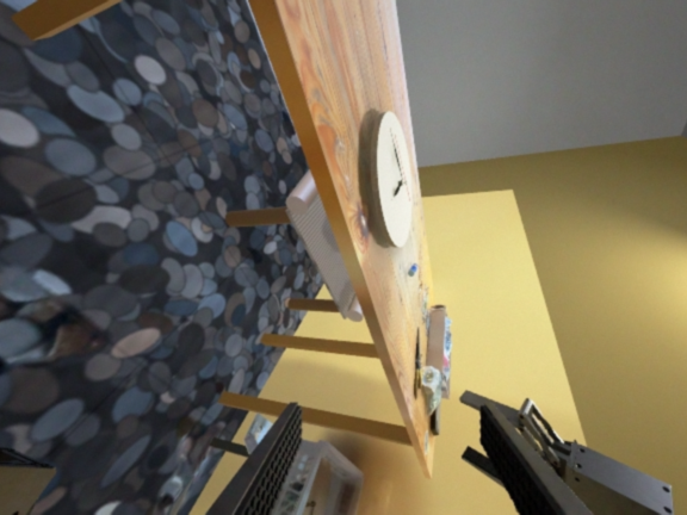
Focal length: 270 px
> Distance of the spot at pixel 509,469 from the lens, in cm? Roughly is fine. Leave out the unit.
10
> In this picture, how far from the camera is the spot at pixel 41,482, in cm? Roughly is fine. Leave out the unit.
55
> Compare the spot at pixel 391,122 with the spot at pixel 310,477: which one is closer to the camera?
spot at pixel 391,122
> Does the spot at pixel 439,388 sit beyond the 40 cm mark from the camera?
yep
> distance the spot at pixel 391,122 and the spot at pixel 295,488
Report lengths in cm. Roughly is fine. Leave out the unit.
81
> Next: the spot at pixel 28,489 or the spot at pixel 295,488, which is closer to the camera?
spot at pixel 28,489
